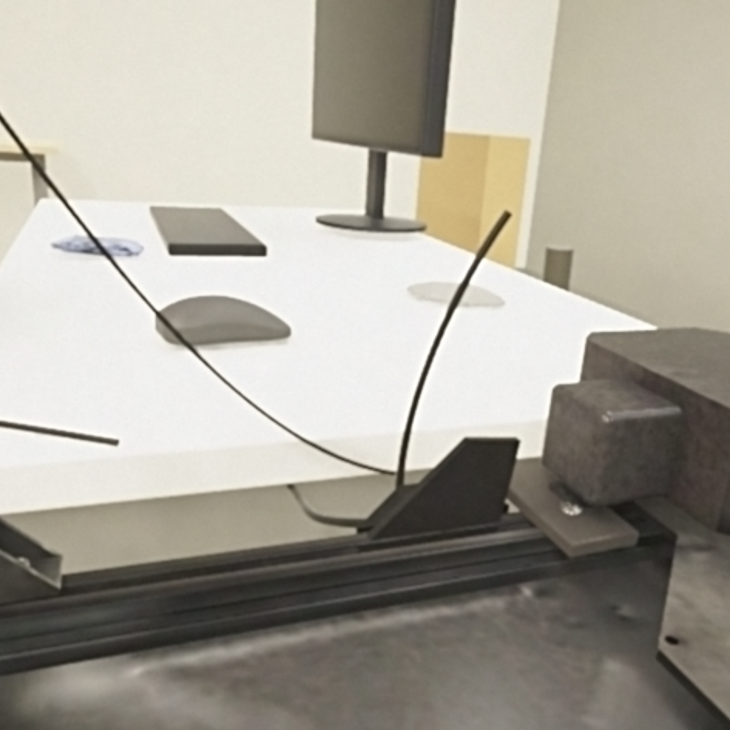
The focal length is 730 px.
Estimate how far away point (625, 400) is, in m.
0.270
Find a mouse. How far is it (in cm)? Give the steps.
Position in the image: (230, 317)
Endpoints: (224, 294), (227, 344)
Span in the image = sqrt((227 - 224)**2 + (344 - 294)**2) = 50 px
Real span ~ 4.2 cm
Depth = focal length * real span / span in the image = 730 * 4.2 / 50 = 61.3 cm
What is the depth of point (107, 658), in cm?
22.4
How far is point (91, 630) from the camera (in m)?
0.223
